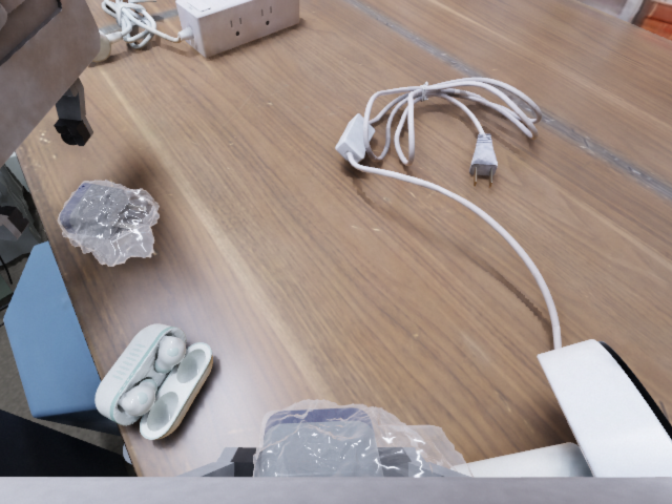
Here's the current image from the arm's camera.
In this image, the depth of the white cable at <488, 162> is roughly 35.5 cm.
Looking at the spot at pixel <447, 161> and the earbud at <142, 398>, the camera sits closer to the earbud at <142, 398>.
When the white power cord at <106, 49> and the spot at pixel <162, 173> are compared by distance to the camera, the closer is the spot at pixel <162, 173>.
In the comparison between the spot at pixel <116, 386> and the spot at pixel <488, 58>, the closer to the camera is the spot at pixel <116, 386>.
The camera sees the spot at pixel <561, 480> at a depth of 10.0 cm.
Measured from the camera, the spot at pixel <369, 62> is 47.1 cm away.
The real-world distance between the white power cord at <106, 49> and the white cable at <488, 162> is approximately 43.6 cm.
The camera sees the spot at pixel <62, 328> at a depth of 69.3 cm.
